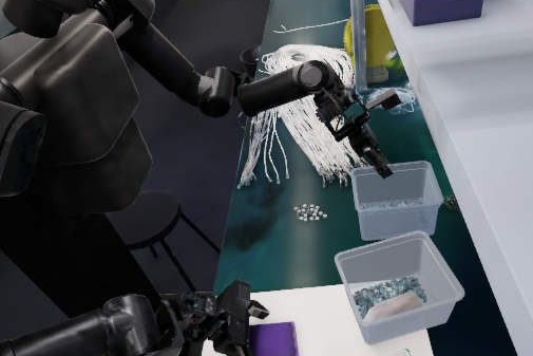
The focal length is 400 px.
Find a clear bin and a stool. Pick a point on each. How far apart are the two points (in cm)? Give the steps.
Clear bin: pixel (419, 180), depth: about 106.1 cm
Stool: pixel (135, 231), depth: about 155.7 cm
Gap across the image: about 96.2 cm
Depth gap = 155.7 - 106.1 = 49.6 cm
Distance = sqrt(gap across the image^2 + depth gap^2) = sqrt(96.2^2 + 49.6^2) = 108.2 cm
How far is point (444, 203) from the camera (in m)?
1.078
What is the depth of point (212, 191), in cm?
241.7
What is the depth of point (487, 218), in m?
0.461
